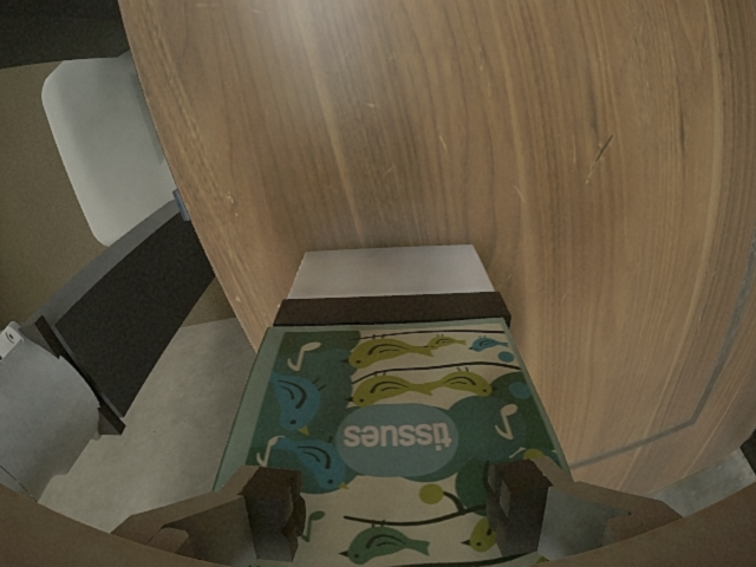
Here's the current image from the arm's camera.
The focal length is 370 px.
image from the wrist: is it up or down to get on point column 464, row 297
Up
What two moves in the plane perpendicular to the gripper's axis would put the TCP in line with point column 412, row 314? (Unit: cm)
Right by 1 cm; up by 4 cm
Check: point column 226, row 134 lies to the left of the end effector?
Yes
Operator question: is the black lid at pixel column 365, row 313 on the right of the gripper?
No
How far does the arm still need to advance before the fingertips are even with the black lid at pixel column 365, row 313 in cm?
Approximately 9 cm
